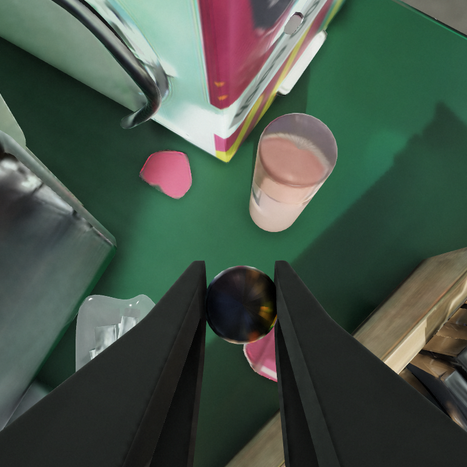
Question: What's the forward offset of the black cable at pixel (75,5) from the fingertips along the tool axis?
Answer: 10.4 cm

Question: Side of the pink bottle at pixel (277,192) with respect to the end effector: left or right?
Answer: right

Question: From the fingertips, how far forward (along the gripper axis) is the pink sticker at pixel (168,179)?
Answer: 19.4 cm

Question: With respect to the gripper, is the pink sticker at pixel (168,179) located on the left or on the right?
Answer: left

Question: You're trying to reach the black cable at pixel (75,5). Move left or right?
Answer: left

